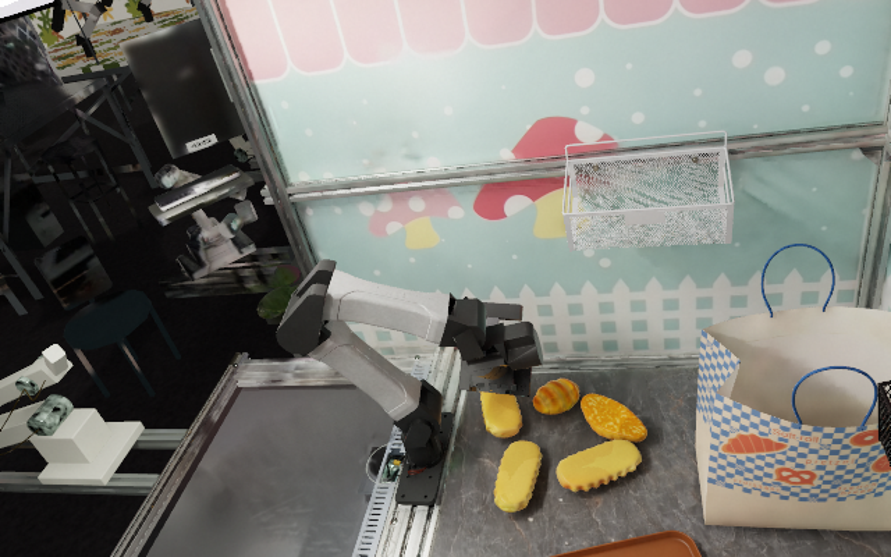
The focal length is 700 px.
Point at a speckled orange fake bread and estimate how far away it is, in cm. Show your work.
Position in the image: (618, 417)
Edges: (580, 404), (645, 437)
Apparent size = sqrt((645 - 580)^2 + (437 - 404)^2) = 73 px
Actual size ≈ 12.9 cm
Distance = focal length * actual size / apparent size = 700 * 12.9 / 73 = 123.7 cm
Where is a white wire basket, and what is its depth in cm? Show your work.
Position in the image: (657, 213)
Edges: (563, 195), (732, 186)
Apparent size = sqrt((732 - 563)^2 + (195 - 186)^2) = 169 px
Actual size ≈ 25.9 cm
Distance = focal length * actual size / apparent size = 700 * 25.9 / 169 = 107.3 cm
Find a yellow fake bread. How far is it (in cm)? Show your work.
Position in the image: (616, 458)
Edges: (559, 482), (637, 448)
Apparent size = sqrt((637 - 559)^2 + (482 - 448)^2) = 85 px
Actual size ≈ 14.0 cm
Distance = focal length * actual size / apparent size = 700 * 14.0 / 85 = 115.3 cm
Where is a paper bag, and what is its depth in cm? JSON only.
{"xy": [797, 403], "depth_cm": 106.6}
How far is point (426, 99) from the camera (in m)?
1.182
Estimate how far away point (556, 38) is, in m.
1.083
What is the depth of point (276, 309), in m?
1.721
